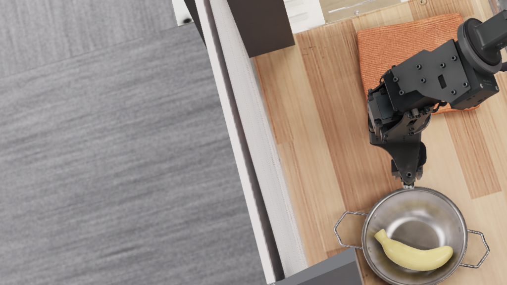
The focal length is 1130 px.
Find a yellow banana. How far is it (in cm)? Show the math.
Location: (403, 251)
Opposite edges: (381, 245), (446, 262)
Size in pixels = √((446 − 381)² + (262 − 245)²) = 67 px
True size ≈ 6.3 cm
Distance = focal length × true size / size in pixels = 1130 × 6.3 / 67 = 106.3 cm
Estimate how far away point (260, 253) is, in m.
0.699
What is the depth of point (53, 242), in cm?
179.1
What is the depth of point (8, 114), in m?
1.871
